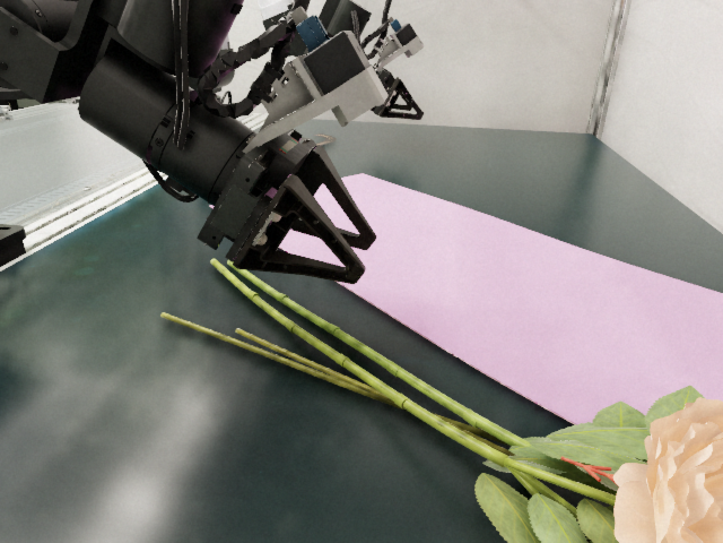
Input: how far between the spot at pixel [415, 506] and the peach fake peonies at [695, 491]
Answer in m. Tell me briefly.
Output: Straight line: 0.125 m.
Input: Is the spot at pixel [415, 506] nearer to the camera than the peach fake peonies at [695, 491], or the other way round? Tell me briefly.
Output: Should be the peach fake peonies at [695, 491].
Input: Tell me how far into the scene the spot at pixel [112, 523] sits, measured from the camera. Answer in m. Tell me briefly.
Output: About 0.233 m from the camera.
